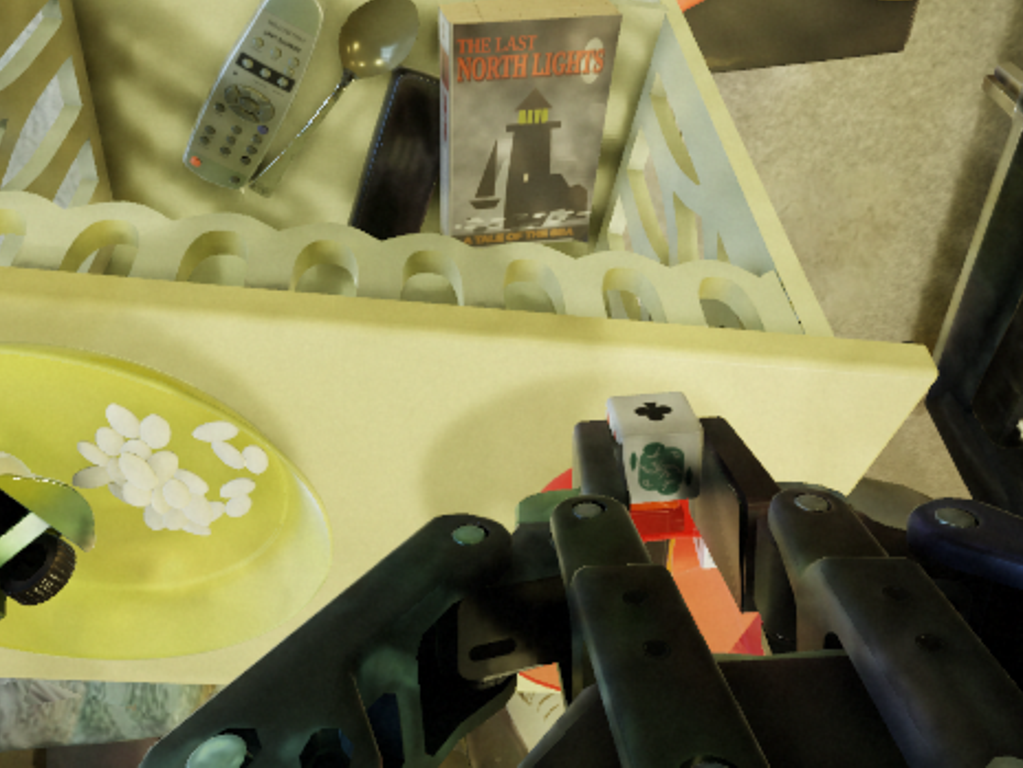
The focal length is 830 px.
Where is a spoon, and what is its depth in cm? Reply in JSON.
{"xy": [375, 38], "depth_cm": 53.8}
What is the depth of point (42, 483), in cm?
27.4
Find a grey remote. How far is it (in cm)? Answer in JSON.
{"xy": [234, 126], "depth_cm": 55.6}
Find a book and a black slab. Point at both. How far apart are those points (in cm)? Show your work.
Book: at (526, 86), depth: about 52.4 cm
Black slab: at (394, 214), depth: about 61.3 cm
Offset in the image plane: about 11.5 cm
Depth offset = 61.3 - 52.4 = 8.9 cm
Distance = sqrt(offset in the image plane^2 + depth offset^2) = sqrt(11.5^2 + 8.9^2) = 14.5 cm
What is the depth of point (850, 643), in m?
0.09
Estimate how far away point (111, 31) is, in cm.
53.0
